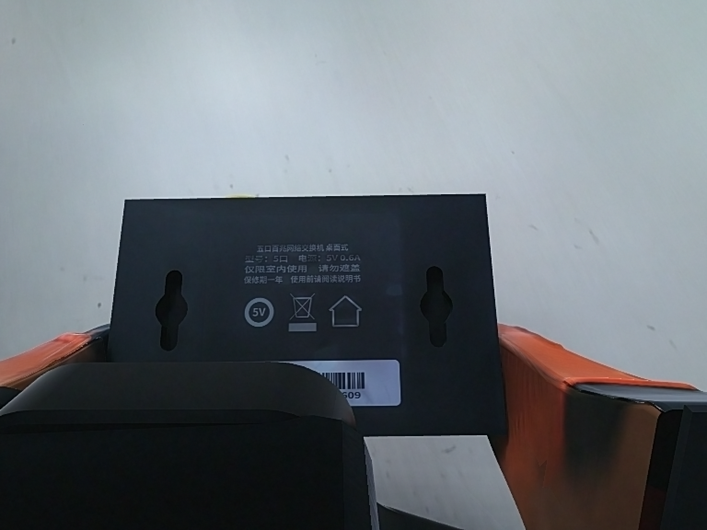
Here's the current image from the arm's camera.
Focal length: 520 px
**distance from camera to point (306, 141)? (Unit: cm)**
25 cm

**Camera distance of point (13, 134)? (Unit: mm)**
251 mm

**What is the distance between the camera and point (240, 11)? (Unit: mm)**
282 mm

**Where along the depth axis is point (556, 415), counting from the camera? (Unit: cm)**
8 cm

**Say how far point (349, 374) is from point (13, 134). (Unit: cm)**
23 cm

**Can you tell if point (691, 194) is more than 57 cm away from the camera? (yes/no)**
No

